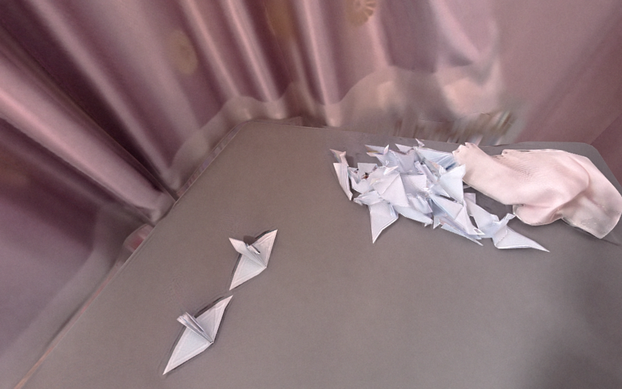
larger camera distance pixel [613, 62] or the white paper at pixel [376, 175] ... pixel [613, 62]
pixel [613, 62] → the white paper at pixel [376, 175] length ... 480 mm
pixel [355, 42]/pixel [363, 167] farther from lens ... pixel [355, 42]
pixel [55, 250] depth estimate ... 281 mm
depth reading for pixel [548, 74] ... 417 mm
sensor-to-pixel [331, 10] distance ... 373 mm
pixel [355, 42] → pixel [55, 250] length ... 566 mm
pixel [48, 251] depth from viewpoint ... 274 mm
